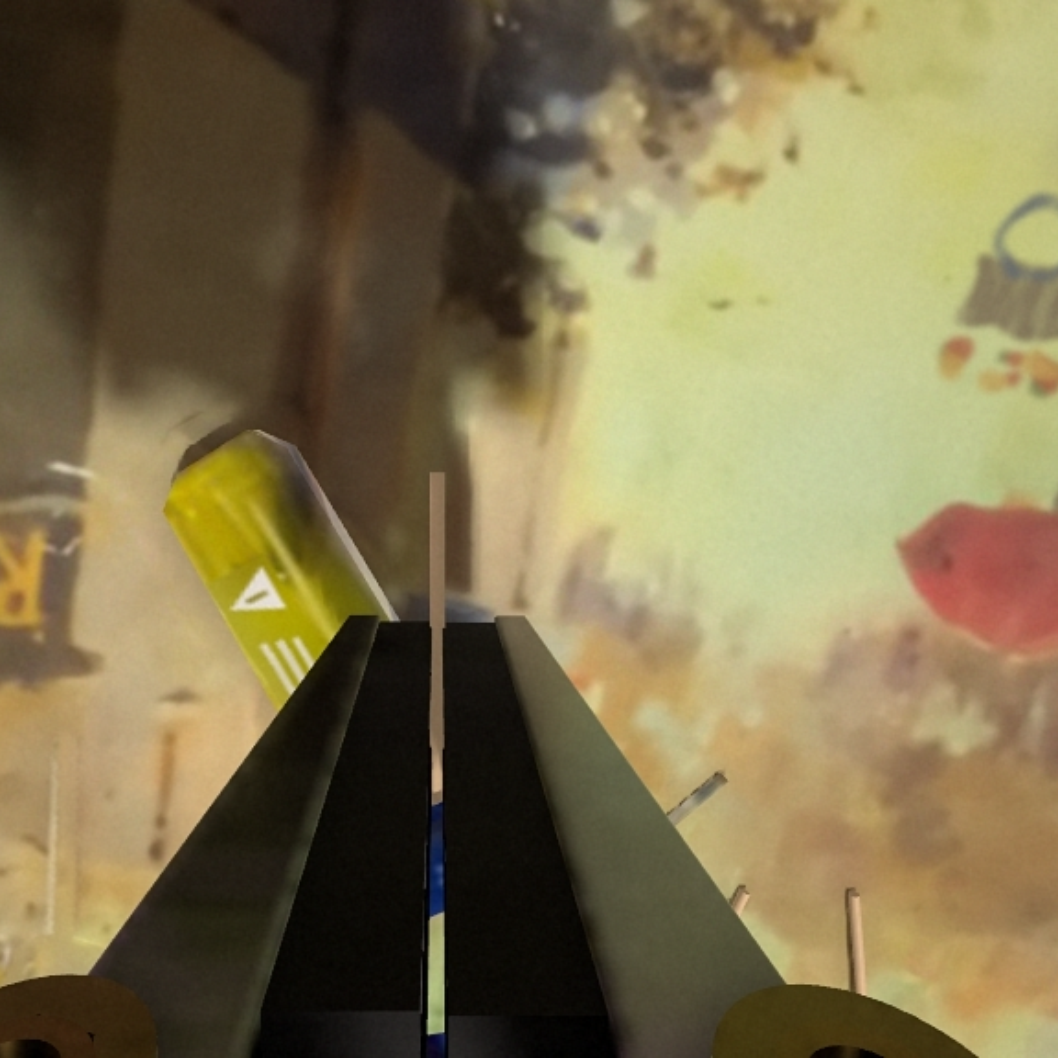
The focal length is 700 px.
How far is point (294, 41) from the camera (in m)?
0.12
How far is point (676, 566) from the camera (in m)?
0.13
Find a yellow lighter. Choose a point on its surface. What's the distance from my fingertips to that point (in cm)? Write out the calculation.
Where the fingertips would meet: at (437, 696), depth ≈ 9.8 cm
Yellow lighter: at (281, 562), depth ≈ 12.4 cm
Ahead = object depth - fingertip depth = 12.4 - 9.8 = 2.6 cm
Right of the fingertips ≈ -2.8 cm
Down from the fingertips ≈ -1.7 cm
Distance = √(ahead² + right² + down²) = √(2.6² + (-2.8)² + (-1.7)²) = 4.2 cm
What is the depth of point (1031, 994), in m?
0.14
